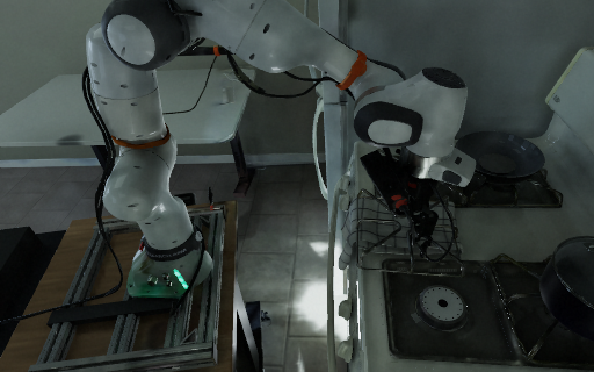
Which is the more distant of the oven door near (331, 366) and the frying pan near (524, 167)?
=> The frying pan.
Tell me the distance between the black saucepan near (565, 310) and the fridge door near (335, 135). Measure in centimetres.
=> 76.5 cm.
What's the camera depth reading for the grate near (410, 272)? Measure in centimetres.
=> 73.7 cm.
